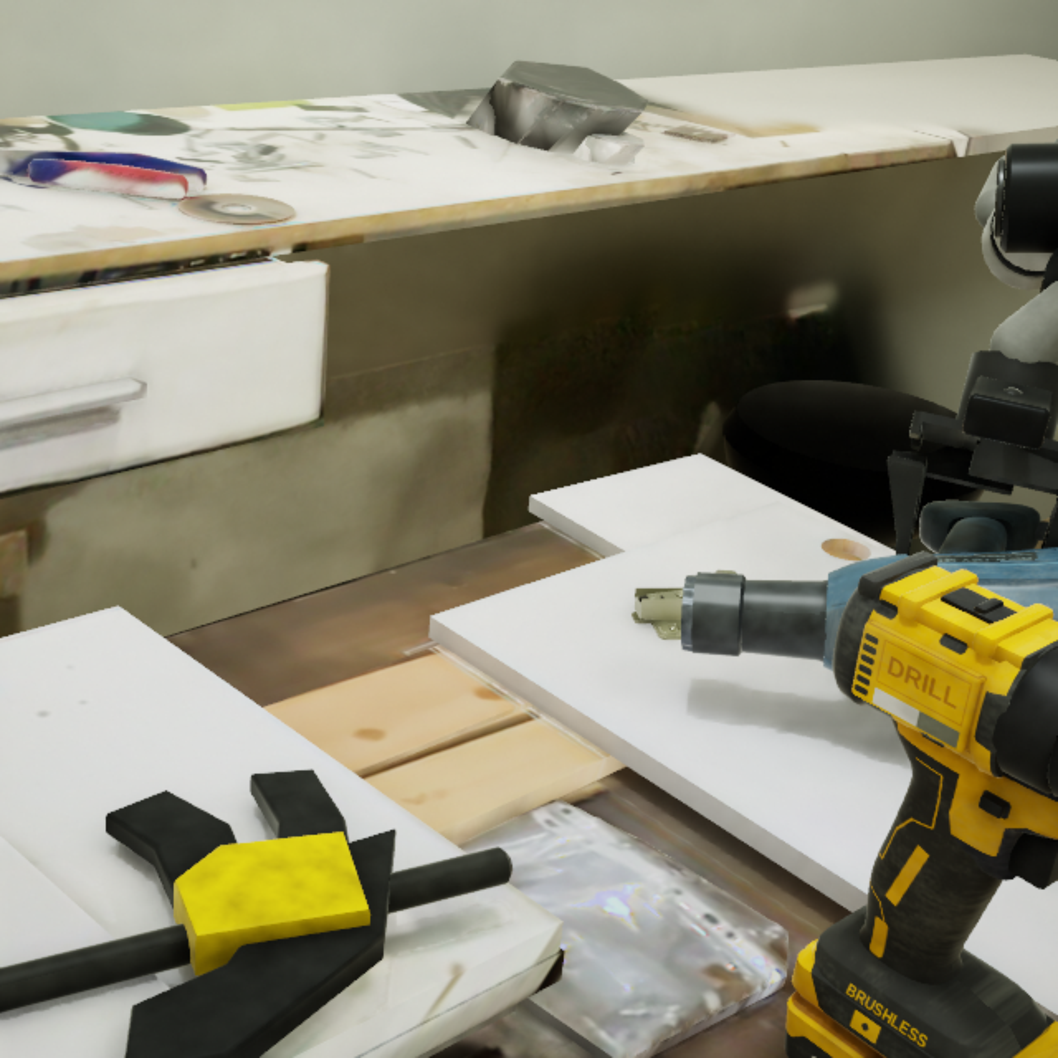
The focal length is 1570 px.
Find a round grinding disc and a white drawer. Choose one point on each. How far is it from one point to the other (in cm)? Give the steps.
Round grinding disc: pixel (195, 207), depth ≈ 112.9 cm
White drawer: pixel (217, 339), depth ≈ 107.3 cm
Gap in the image plane ≈ 10.5 cm
Depth gap = 112.9 - 107.3 = 5.6 cm
Straight-line distance = √(gap in the image plane² + depth gap²) = √(10.5² + 5.6²) = 11.9 cm
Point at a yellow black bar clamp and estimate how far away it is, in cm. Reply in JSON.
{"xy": [321, 923], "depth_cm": 59.9}
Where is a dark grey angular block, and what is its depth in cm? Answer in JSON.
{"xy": [595, 123], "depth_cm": 136.6}
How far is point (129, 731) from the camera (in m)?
0.77
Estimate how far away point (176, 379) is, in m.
1.06
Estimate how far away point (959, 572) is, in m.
0.62
